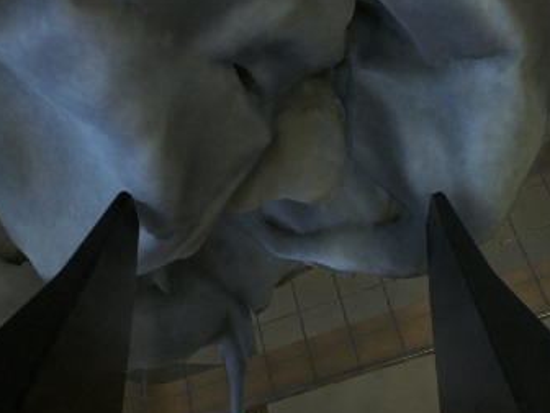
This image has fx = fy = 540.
Tell me whether point [182, 264] is closer to the camera than point [382, 59].
Answer:
no
Tell me the distance from the viewpoint to point [99, 246].
Answer:
Maybe 0.119 m.
Which sits further from the lens, point [84, 281] or point [501, 220]?
Answer:
It's point [501, 220].
Determine the distance from point [182, 264] to point [85, 169].
Answer:
Estimated: 0.130 m.
What's the depth to point [429, 189]?
Answer:
About 0.142 m.
